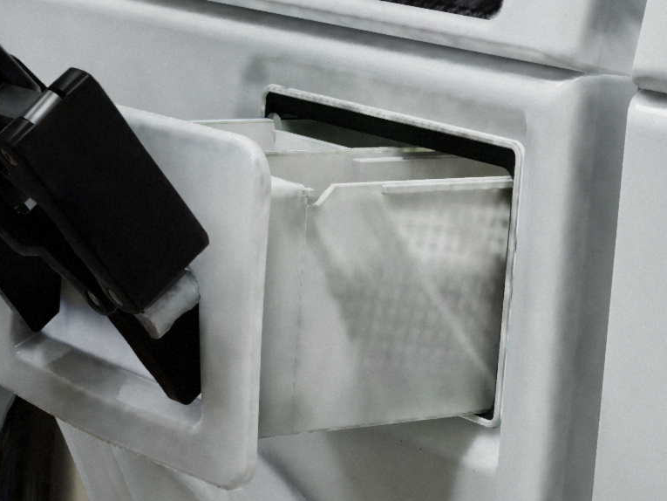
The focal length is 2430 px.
For this image, determine the depth of the surface at (234, 277). Report lengths in centimetres. Roughly is fine.
The surface at (234, 277) sits about 62 cm away.
For this image, determine the depth of the surface at (276, 329). Report lengths in centimetres. Roughly is fine.
The surface at (276, 329) sits about 64 cm away.
For this image, determine the depth of the surface at (299, 311). Report lengths in centimetres. Roughly is fine.
The surface at (299, 311) sits about 64 cm away.
For this image, determine the depth of the surface at (95, 315). Report lengths in centimetres. Roughly is fine.
The surface at (95, 315) sits about 70 cm away.
For this image, determine the depth of the surface at (228, 315). Report lengths in centimetres. Roughly is fine.
The surface at (228, 315) sits about 62 cm away.
For this image, determine the depth of the surface at (70, 107). Report lengths in centimetres. Roughly is fine.
The surface at (70, 107) sits about 58 cm away.
Tell me how far into the scene the surface at (266, 126) sits, measured from the camera. Report lengths in centimetres. Roughly is fine.
I'd say 76 cm.
